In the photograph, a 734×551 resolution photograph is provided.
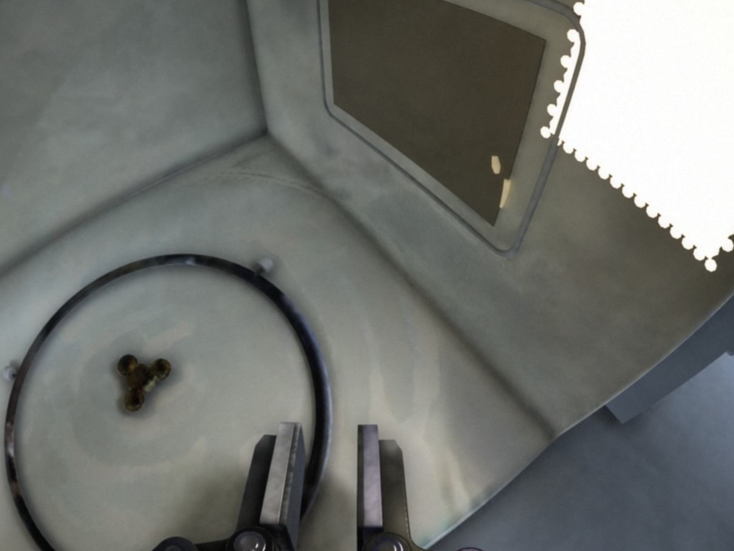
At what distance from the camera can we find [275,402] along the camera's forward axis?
0.158 m

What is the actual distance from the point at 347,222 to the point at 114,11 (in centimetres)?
18.9

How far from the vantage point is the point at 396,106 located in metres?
0.136

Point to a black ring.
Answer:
(322,416)

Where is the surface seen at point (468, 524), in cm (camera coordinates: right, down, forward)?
(4.9, 11.9, 16.0)

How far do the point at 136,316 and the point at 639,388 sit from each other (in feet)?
0.845

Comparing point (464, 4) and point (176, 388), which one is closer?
point (464, 4)

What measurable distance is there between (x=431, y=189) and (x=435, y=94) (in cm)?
3.9

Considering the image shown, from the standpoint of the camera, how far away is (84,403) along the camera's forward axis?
0.151m

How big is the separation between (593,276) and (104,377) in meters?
0.209

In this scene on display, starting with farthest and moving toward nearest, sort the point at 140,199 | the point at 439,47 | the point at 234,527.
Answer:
the point at 140,199, the point at 234,527, the point at 439,47

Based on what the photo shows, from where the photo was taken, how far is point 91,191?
0.723ft

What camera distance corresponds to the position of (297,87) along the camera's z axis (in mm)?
201

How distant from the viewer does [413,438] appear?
5.88 inches

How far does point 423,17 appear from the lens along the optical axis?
0.101 metres

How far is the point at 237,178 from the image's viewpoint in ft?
0.816

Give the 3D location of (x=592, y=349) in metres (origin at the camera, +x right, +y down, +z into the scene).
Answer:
(0.071, 0.023, 0.109)

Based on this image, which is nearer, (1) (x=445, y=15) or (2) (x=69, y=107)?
(1) (x=445, y=15)
